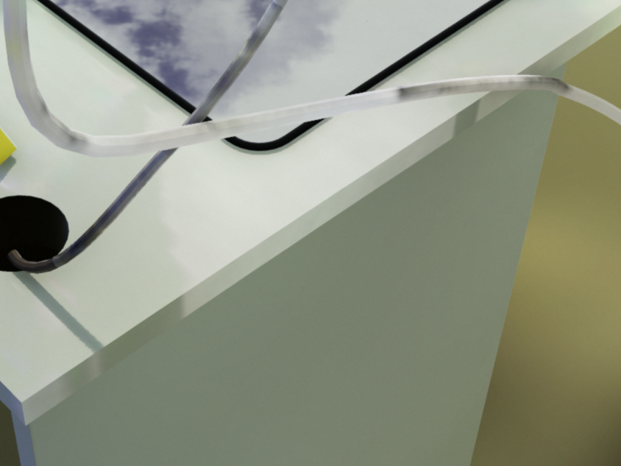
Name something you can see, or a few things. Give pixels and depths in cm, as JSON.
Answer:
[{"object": "plug cord", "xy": [18, 48], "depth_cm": 52.3}]

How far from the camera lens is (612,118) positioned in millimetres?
990

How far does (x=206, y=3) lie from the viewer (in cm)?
89.9

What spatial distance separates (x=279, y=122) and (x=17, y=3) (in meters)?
0.20

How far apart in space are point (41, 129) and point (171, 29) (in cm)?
33.4

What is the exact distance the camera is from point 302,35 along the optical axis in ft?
2.90

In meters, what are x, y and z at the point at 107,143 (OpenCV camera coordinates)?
(-0.084, -0.037, 0.597)

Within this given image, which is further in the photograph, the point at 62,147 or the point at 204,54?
the point at 204,54

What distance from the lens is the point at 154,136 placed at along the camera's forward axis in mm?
622

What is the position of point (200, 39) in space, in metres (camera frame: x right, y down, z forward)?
(-0.067, -0.118, 0.876)

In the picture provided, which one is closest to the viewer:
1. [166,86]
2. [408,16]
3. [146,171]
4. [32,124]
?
[32,124]

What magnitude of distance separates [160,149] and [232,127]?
0.05 m

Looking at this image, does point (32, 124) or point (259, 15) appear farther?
point (259, 15)

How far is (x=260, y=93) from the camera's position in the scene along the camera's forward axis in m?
0.85

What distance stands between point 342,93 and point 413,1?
0.10 metres

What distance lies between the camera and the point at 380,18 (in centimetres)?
89.8

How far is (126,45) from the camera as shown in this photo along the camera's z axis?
0.87 meters

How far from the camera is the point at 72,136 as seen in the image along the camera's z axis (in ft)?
1.89
